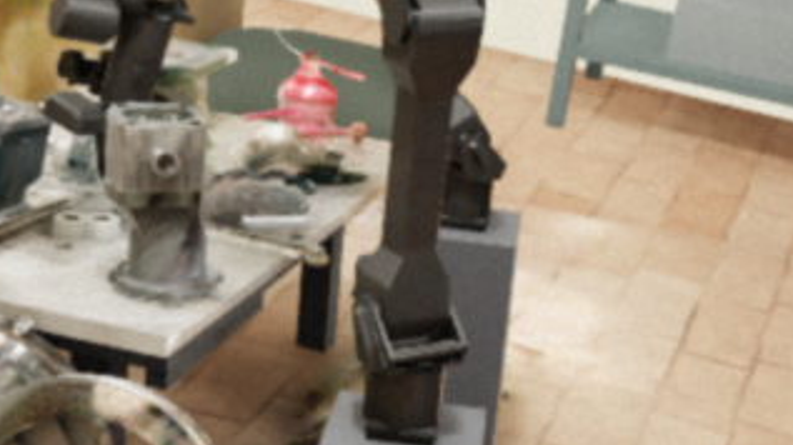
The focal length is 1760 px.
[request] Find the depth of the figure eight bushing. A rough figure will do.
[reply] Around 2.0 m.
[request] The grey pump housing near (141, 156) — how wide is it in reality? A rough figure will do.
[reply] Around 0.1 m.
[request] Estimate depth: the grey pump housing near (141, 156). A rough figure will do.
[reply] Around 1.8 m.
